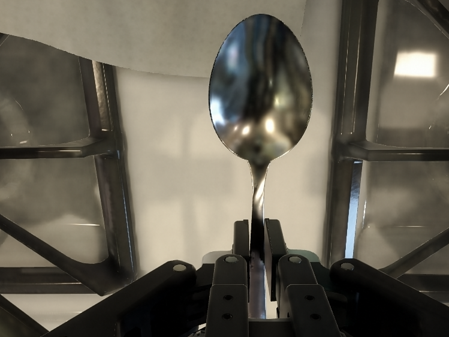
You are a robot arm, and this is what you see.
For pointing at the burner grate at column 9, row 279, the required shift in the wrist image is down.
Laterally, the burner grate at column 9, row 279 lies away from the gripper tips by 184 mm to the left.
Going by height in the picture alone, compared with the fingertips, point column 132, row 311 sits lower.
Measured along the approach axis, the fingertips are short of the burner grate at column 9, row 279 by 93 mm.
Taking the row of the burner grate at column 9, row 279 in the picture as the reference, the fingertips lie above it.
